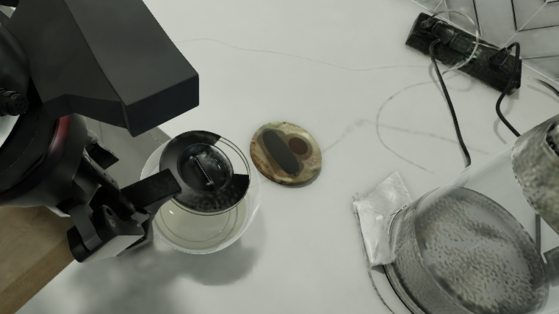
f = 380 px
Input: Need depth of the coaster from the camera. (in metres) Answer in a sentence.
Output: The coaster lies at roughly 0.51 m from the camera.
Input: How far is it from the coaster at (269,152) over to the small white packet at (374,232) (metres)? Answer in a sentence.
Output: Measured in 3D, the distance from the coaster at (269,152) to the small white packet at (374,232) is 0.16 m.
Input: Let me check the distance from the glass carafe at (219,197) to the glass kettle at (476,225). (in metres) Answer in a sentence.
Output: In the real scene, the glass carafe at (219,197) and the glass kettle at (476,225) are separated by 0.23 m, point to point.
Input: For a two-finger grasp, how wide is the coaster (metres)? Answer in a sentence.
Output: The coaster is roughly 0.10 m across.
